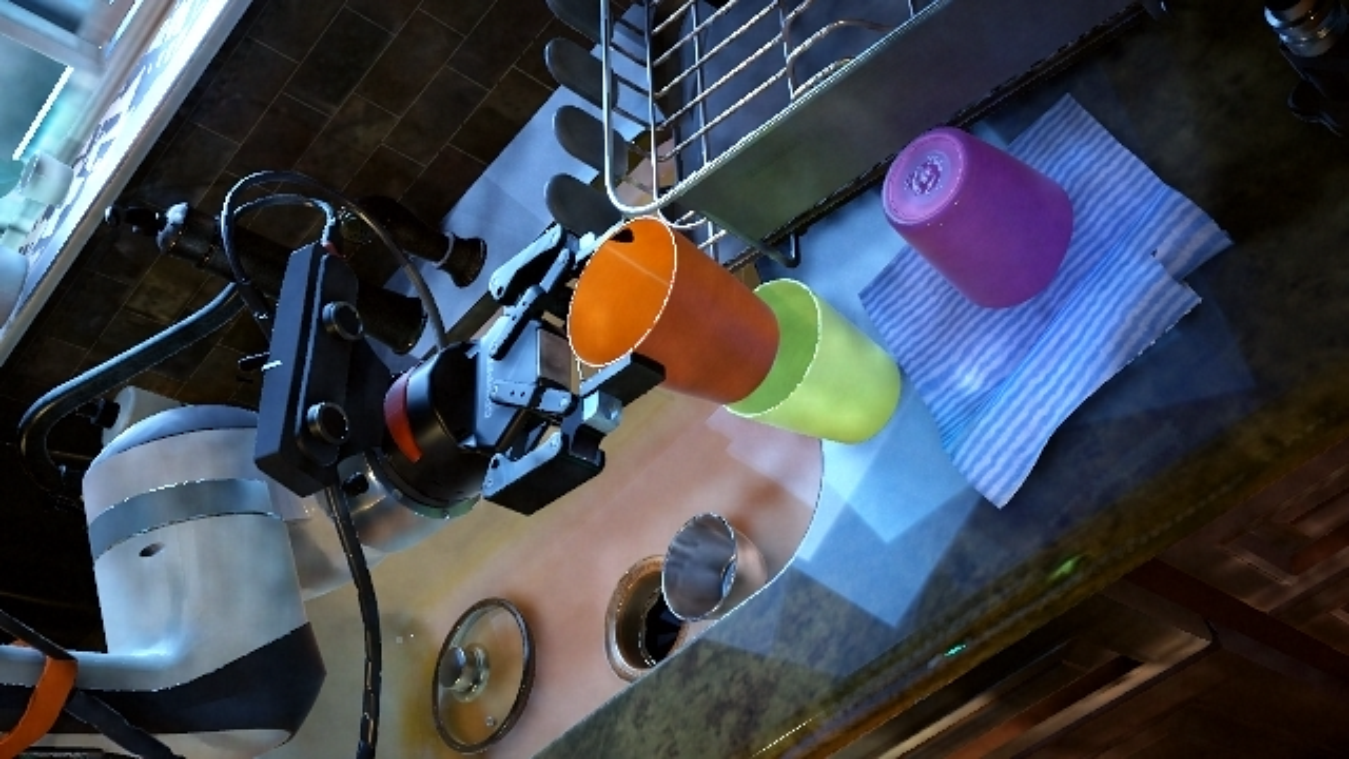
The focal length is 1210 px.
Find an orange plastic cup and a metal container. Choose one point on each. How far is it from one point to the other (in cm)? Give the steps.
Orange plastic cup: pixel (614, 302), depth: about 60.4 cm
Metal container: pixel (705, 572), depth: about 103.4 cm
Difference in the image plane: about 21.1 cm
Depth difference = 103.4 - 60.4 = 43.0 cm
Straight-line distance = sqrt(difference in the image plane^2 + depth difference^2) = sqrt(21.1^2 + 43.0^2) = 47.9 cm
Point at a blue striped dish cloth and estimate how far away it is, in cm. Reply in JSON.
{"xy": [993, 384], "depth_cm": 61.5}
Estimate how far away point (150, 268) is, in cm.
111.6
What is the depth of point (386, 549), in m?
0.67
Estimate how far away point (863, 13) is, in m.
0.78
